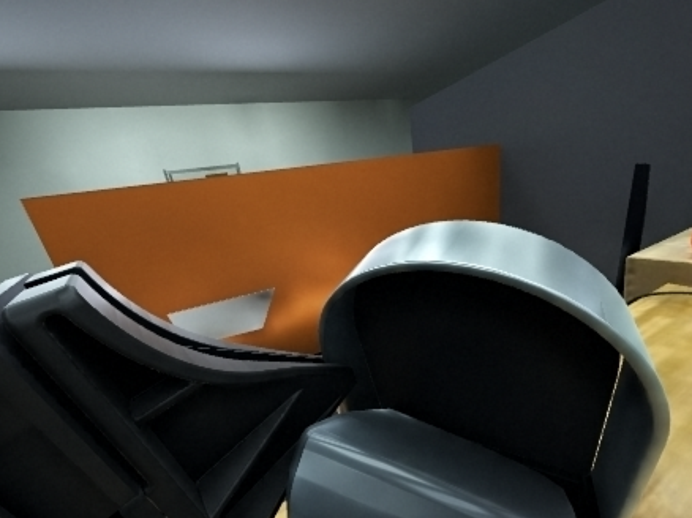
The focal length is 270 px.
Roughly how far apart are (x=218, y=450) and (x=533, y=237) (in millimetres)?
128

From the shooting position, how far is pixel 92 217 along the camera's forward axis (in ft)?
4.327

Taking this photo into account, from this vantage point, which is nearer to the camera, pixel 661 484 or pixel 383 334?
pixel 383 334

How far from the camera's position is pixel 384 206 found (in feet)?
6.243

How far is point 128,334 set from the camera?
0.212 feet

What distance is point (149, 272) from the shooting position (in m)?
1.433

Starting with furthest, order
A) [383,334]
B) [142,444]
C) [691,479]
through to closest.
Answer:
1. [691,479]
2. [383,334]
3. [142,444]

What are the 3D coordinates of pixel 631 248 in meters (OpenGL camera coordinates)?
(1.432, 0.048, -1.299)

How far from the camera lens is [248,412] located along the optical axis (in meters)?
0.101

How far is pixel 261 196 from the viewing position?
1584mm

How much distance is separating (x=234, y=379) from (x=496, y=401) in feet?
0.381

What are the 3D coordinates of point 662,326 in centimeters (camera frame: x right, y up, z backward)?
(80.6, -17.1, -64.3)

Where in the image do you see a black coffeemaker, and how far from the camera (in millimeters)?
(501, 447), 136 millimeters

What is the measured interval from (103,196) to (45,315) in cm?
165.9

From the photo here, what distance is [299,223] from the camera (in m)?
1.690

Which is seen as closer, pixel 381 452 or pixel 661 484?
pixel 381 452

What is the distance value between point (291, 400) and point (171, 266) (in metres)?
1.607

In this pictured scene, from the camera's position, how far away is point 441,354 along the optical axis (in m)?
0.125
